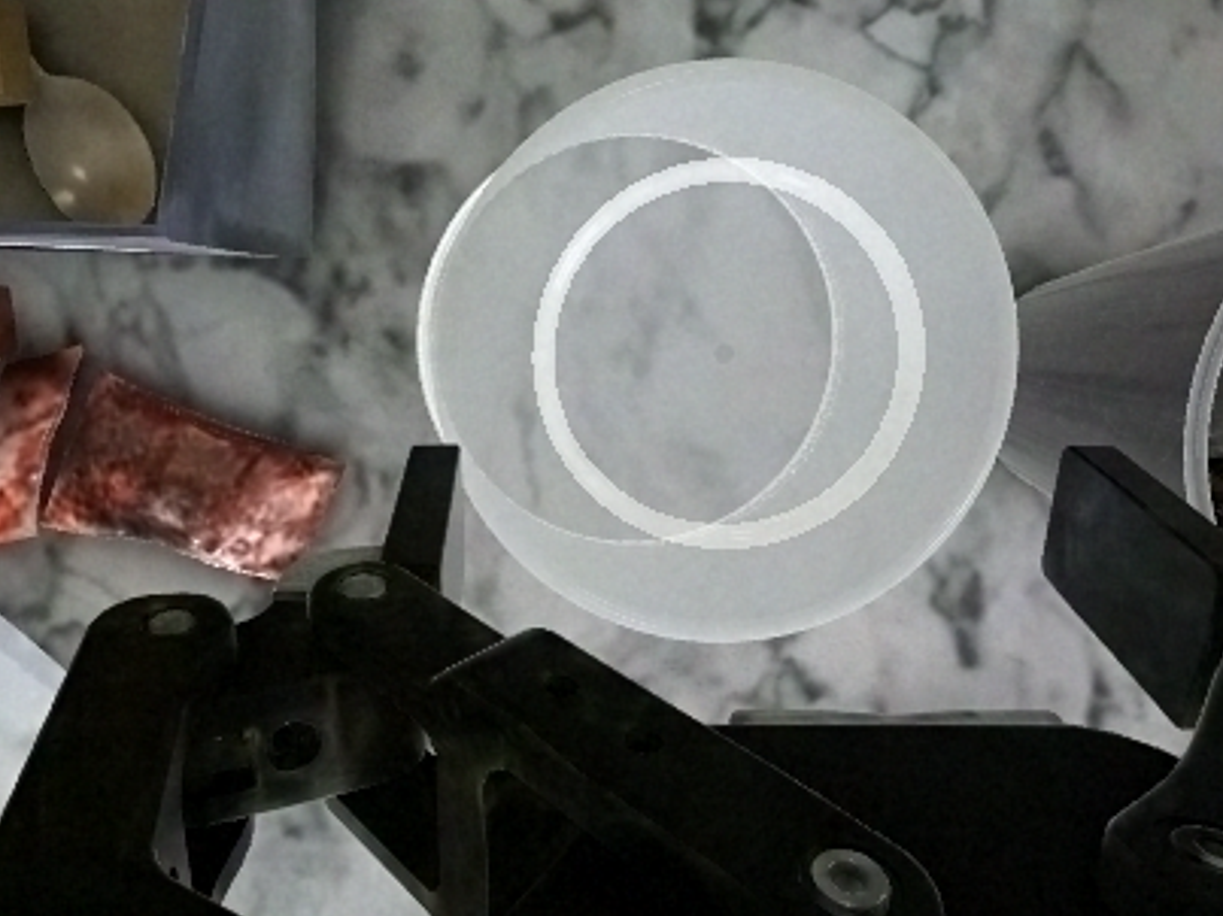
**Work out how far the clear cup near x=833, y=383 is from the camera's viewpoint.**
6.2 in

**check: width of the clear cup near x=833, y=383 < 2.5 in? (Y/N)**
N

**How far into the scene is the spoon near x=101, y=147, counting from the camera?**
11.1 in

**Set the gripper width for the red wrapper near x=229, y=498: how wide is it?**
1.4 in

